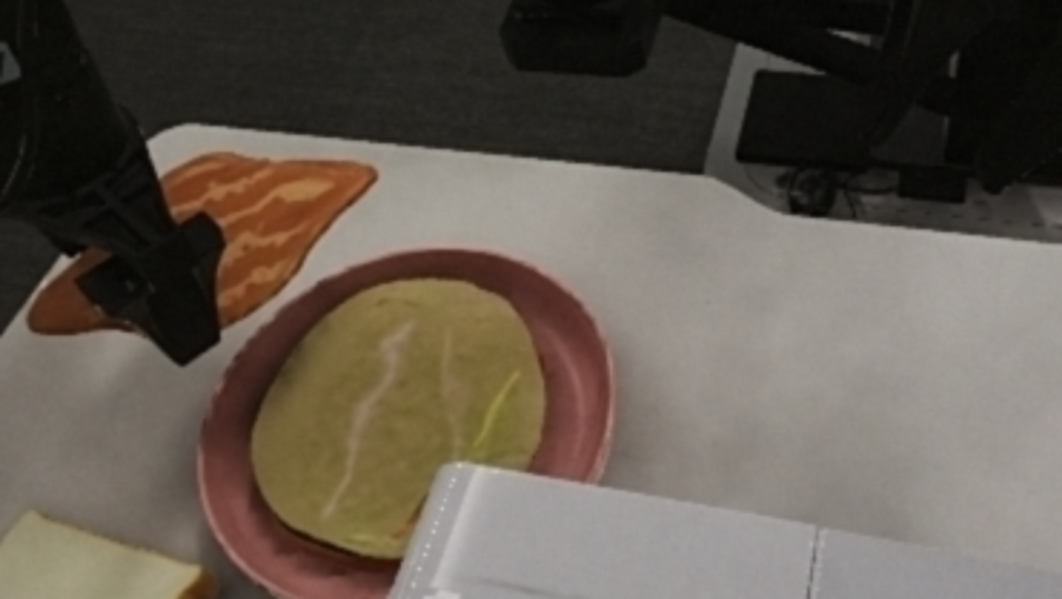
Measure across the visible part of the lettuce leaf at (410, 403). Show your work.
Physical span: about 15.5 cm
Edges: (267, 504), (524, 324)
Apparent span = sqrt((524 - 267)^2 + (504 - 324)^2) = 314 px
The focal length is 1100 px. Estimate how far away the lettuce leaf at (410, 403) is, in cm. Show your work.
Distance = focal length * physical span / apparent span = 1100 * 15.5 / 314 = 54.3 cm
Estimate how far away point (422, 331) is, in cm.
59.3
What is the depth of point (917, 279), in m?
0.610
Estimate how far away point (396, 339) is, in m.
0.591
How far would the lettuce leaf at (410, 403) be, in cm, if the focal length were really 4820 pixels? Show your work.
Distance = focal length * physical span / apparent span = 4820 * 15.5 / 314 = 237.9 cm
